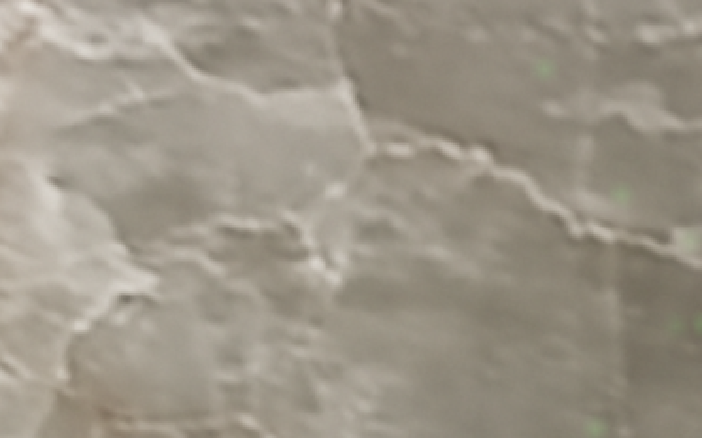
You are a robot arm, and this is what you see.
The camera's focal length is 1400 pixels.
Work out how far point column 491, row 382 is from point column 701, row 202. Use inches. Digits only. 0.9
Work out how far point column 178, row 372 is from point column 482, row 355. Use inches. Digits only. 1.1
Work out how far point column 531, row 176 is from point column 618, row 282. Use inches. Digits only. 0.5
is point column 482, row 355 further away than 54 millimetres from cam yes
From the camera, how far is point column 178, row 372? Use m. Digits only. 0.125
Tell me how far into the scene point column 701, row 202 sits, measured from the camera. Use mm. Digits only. 122
